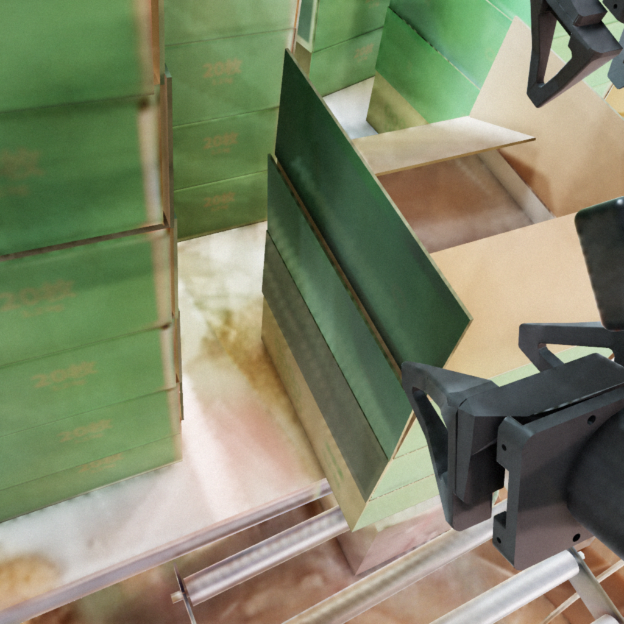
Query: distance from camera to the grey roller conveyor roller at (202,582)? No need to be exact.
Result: 60 cm
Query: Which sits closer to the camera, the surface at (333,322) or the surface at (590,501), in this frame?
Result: the surface at (590,501)
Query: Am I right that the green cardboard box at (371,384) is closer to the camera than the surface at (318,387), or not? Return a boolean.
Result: true
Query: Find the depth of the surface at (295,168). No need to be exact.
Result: 47 cm
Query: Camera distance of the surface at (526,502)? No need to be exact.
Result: 23 cm
